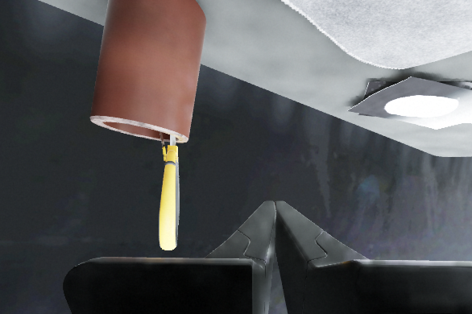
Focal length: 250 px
left/right distance from the fingertips to the brown cup seen at (x=155, y=39)
A) left by 85mm B) right by 85mm
=> A
Is the gripper going to be short of the flat packet seen at (x=415, y=97) even after moving 100mm in the direction it points?
A) No B) Yes
=> B
Compute the up-down displacement of the spot at pixel (x=360, y=22) from the gripper's pointing axis in the gripper's frame.
A) down by 95mm B) up by 95mm
=> B
